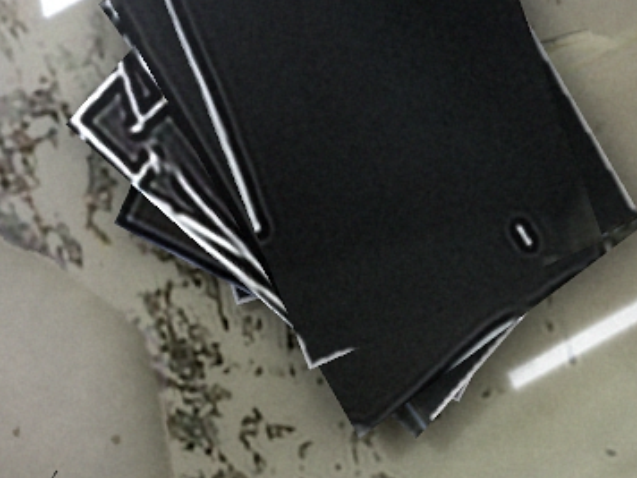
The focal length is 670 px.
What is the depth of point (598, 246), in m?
0.16
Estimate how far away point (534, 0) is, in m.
0.17
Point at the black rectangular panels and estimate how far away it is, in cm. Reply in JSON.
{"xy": [342, 47], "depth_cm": 15.8}
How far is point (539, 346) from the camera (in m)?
0.17
